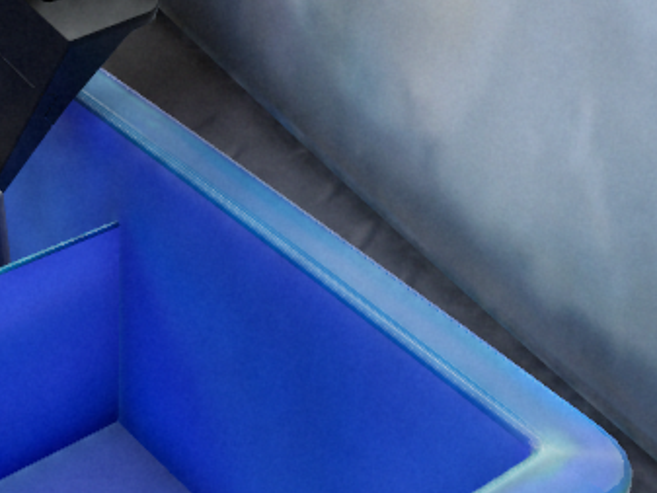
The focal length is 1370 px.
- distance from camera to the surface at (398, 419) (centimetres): 28.5
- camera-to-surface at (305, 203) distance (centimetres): 48.4
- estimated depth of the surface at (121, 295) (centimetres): 35.9
